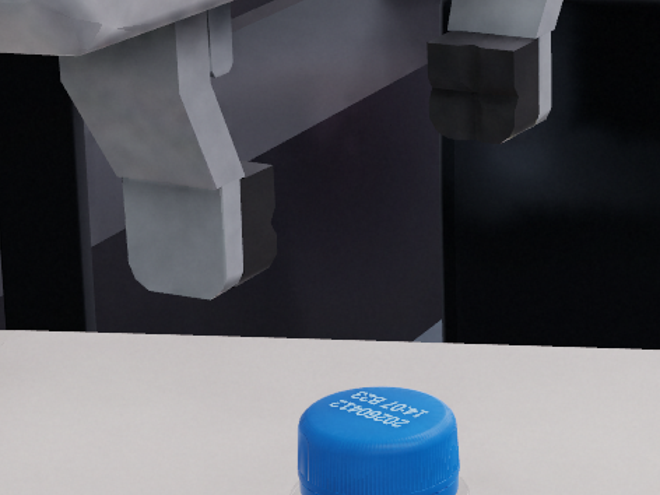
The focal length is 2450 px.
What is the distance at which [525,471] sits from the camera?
0.80 m

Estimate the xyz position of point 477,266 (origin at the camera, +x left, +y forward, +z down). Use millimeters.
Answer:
(-133, 2204, 17)

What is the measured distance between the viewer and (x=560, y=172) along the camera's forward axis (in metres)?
2.16

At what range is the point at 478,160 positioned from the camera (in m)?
2.17

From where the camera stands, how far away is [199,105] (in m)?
0.35

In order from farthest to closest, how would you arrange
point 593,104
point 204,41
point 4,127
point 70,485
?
point 593,104
point 4,127
point 70,485
point 204,41

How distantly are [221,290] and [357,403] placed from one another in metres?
0.07

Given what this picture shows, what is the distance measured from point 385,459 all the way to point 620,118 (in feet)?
5.72

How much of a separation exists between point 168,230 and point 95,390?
52.7 cm

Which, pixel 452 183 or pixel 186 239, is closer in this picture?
pixel 186 239

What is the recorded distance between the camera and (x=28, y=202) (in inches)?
66.69

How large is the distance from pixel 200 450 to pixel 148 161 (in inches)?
18.81

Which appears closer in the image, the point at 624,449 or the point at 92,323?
the point at 624,449

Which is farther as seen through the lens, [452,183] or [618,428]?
[452,183]

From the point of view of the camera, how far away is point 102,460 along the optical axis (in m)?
0.82

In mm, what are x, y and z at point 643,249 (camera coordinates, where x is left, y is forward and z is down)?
(-278, 2167, 2)

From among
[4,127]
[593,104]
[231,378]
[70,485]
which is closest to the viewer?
[70,485]

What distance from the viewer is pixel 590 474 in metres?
0.80

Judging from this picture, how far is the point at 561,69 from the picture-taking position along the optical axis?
2131mm

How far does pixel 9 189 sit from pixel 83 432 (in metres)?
0.86

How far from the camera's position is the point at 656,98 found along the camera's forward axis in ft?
6.96

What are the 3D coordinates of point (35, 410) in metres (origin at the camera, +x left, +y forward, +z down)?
(0.104, 0.869, 0.058)

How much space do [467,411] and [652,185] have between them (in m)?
1.32
